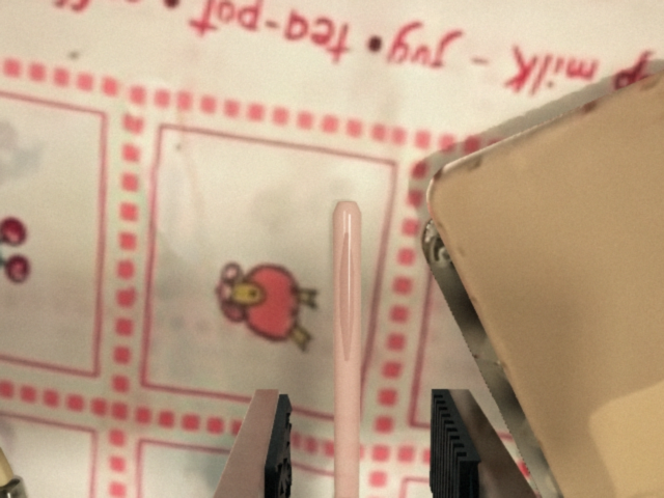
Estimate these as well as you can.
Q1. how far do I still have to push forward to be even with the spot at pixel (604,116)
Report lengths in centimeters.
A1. The approach-axis offset between the TCP and the spot at pixel (604,116) is 1.9 cm.

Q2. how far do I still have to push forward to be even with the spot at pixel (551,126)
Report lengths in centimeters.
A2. The approach-axis offset between the TCP and the spot at pixel (551,126) is 1.6 cm.

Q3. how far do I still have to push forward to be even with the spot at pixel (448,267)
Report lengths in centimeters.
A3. The approach-axis offset between the TCP and the spot at pixel (448,267) is 2.0 cm.

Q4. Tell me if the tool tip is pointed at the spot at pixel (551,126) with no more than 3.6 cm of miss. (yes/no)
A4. no

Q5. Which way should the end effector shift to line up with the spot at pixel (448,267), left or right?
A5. In the photo, the spot at pixel (448,267) is found to the right of the gripper.

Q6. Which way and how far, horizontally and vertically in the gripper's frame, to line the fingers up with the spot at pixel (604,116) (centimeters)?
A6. In gripper coordinates, pointing the fingers straight at the spot at pixel (604,116) calls for a shift of 6.0 cm to the right and 7.6 cm up.

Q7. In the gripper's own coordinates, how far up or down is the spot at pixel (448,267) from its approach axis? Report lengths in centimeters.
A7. For the arm to point straight at the spot at pixel (448,267), its up/down shift in the gripper's own frame is 3.8 cm up.

